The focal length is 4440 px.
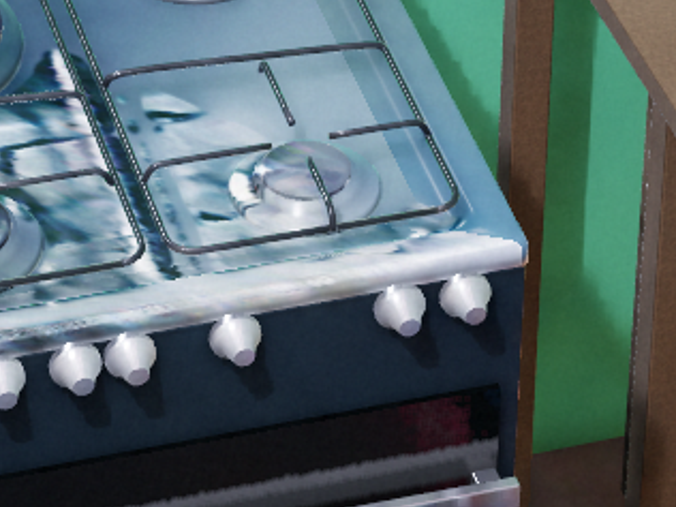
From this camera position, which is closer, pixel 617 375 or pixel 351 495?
pixel 351 495

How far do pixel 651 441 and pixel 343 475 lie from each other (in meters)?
0.460

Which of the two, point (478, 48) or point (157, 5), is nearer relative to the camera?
point (157, 5)

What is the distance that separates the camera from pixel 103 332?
10.385ft

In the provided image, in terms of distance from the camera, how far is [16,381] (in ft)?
10.326

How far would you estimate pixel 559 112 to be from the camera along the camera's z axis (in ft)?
13.257

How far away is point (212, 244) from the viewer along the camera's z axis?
320.0cm

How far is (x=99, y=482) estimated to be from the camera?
127.76 inches

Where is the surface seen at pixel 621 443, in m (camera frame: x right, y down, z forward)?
(0.274, 0.184, 4.305)

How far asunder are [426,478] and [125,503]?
23.6 centimetres

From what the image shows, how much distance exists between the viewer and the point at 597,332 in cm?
422.1

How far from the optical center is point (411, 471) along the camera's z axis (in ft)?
10.926

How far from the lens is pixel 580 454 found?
4292 mm

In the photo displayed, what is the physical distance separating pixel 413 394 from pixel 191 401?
0.570 ft

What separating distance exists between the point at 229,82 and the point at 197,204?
15.2 centimetres

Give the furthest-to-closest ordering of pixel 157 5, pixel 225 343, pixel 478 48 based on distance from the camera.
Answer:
pixel 478 48
pixel 157 5
pixel 225 343

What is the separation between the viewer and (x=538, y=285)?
4.016 m

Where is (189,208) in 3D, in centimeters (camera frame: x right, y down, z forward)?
(-11.0, -3.3, 327.9)

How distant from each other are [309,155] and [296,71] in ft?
0.447

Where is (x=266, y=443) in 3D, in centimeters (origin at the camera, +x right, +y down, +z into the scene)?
(-5.3, 14.0, 327.0)

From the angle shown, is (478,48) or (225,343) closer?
(225,343)

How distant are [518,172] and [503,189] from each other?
32 millimetres

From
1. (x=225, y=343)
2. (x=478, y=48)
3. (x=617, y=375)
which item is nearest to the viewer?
(x=225, y=343)
